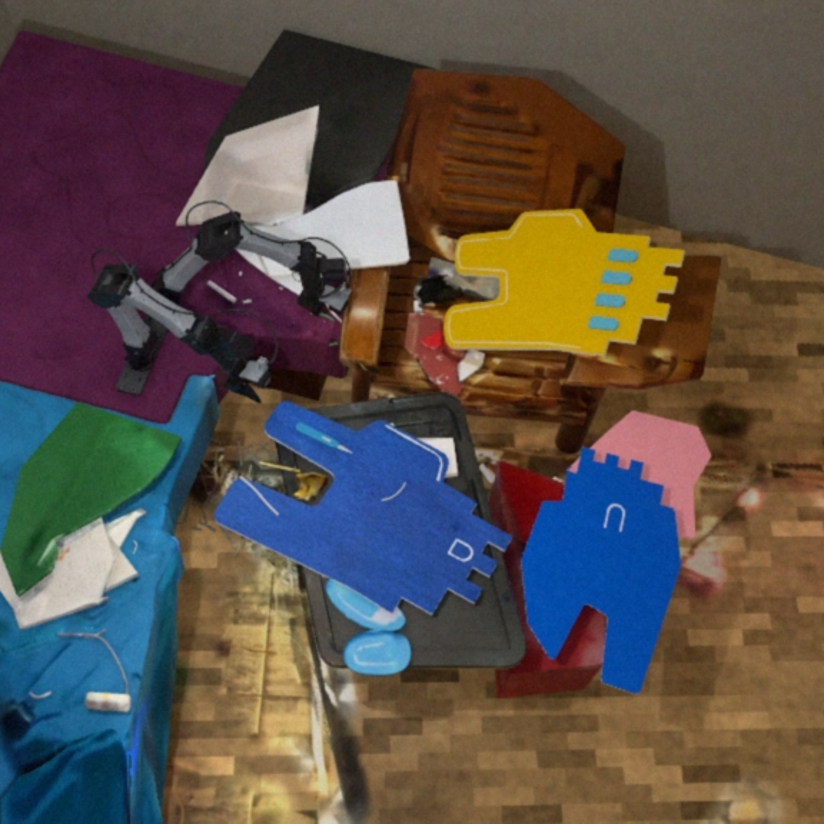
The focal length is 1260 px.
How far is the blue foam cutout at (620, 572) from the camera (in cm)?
340.9
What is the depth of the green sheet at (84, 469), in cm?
313.3
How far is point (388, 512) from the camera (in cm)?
338.3
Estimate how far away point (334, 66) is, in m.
3.991
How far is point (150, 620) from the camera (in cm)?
317.5
